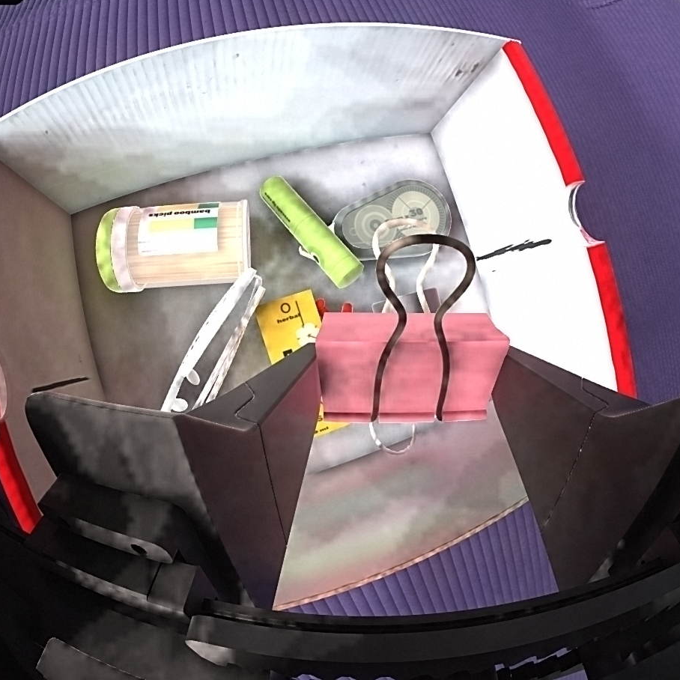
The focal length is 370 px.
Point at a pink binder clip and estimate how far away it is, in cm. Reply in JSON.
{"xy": [428, 378], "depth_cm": 9.9}
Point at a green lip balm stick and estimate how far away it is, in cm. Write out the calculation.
Position in the image: (318, 237)
Edge pixels: (298, 241), (321, 220)
Span in pixels = sqrt((321 - 298)^2 + (241 - 220)^2) = 31 px
Real span ≈ 1.7 cm
Depth = focal length * real span / span in pixels = 370 * 1.7 / 31 = 20.3 cm
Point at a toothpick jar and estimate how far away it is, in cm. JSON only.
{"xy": [172, 255], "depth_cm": 15.8}
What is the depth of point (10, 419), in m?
0.086
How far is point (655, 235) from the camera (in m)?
0.319
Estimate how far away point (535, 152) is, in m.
0.166
